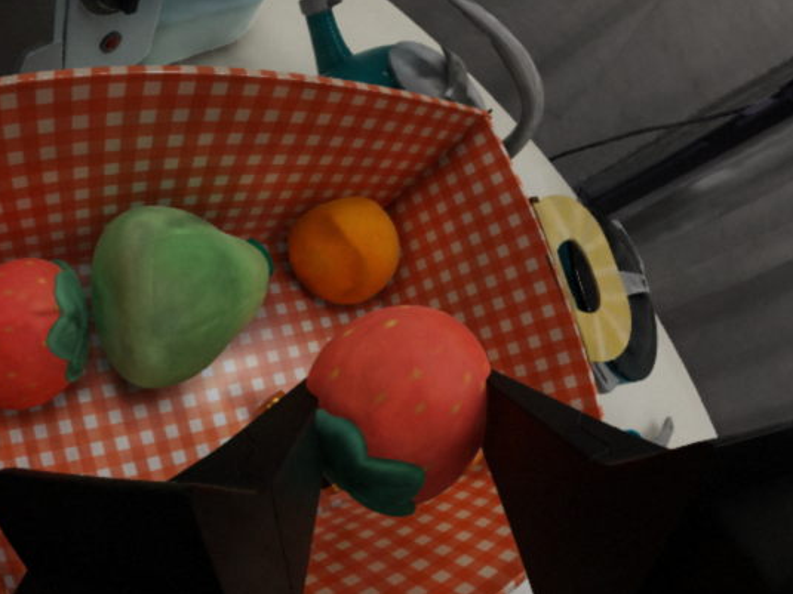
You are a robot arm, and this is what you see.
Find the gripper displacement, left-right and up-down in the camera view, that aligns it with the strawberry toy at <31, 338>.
4.3 inches left / 0.5 inches up
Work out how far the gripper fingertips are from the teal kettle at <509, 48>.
about 7.0 inches
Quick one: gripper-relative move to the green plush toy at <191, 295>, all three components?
2.4 inches left / 0.7 inches up / 1.1 inches forward
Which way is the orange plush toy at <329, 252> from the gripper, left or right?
left
